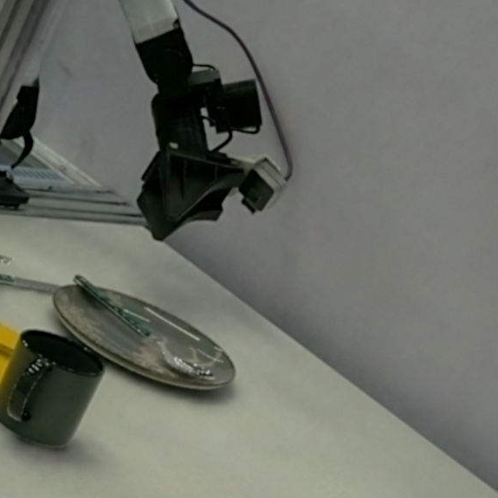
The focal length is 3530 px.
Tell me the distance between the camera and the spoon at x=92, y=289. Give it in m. Around 3.88 metres
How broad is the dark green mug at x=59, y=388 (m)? Around 0.09 metres
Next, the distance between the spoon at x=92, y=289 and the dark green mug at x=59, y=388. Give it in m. Around 0.46 metres
